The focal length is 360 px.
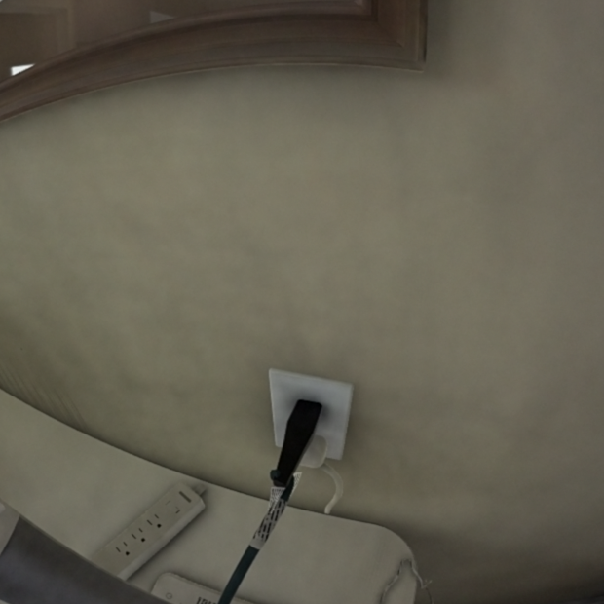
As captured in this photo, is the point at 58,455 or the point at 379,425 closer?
the point at 379,425

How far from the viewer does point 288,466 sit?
245mm

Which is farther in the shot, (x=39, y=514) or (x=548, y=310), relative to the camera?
(x=39, y=514)

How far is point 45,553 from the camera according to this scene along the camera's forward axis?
0.08 m

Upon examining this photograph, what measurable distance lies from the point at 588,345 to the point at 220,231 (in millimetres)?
278

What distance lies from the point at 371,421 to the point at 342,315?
115 millimetres

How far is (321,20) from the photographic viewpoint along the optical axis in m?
0.13

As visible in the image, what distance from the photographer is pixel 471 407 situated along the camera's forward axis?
0.26 metres

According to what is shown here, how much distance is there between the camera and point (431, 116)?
16.0 centimetres

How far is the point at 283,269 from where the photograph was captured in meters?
0.23

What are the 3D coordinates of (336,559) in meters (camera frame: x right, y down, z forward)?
(0.049, 0.319, 0.362)

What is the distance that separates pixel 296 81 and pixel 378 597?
50.3cm

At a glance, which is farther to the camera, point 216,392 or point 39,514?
point 39,514

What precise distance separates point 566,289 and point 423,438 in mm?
180

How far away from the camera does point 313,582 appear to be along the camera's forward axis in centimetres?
33.7

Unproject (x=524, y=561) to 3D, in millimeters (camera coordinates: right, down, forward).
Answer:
(417, 461, 438)

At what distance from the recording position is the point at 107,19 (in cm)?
14.4
